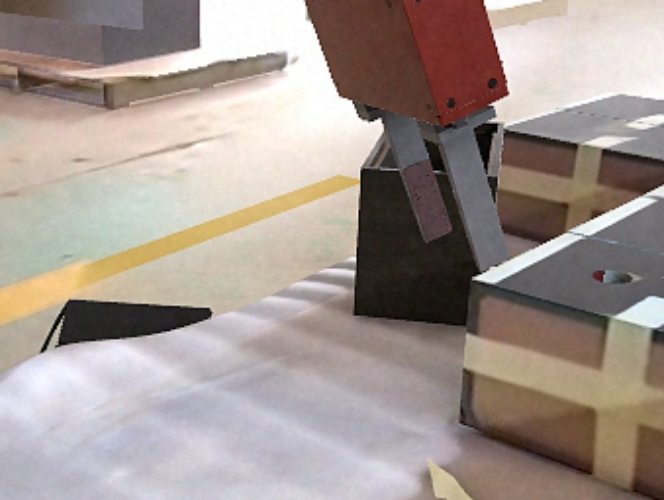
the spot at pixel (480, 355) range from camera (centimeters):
71.0
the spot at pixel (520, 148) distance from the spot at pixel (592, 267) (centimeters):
39.7
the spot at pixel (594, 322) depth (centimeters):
65.2
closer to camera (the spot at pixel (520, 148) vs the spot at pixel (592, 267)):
spot at pixel (592, 267)
